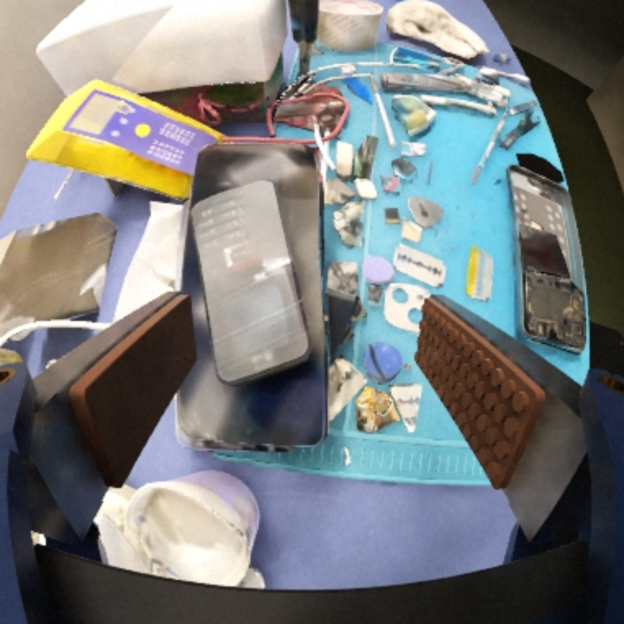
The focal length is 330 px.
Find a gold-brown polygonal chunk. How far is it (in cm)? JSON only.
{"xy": [367, 410], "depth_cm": 21.5}
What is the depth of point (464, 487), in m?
0.217
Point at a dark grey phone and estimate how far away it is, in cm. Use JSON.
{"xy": [239, 269], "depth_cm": 15.4}
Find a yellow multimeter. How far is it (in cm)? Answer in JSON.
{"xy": [140, 136], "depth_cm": 18.3}
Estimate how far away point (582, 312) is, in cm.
21.0
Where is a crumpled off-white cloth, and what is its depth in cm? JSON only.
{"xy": [438, 27], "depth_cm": 24.1}
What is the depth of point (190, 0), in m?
0.116
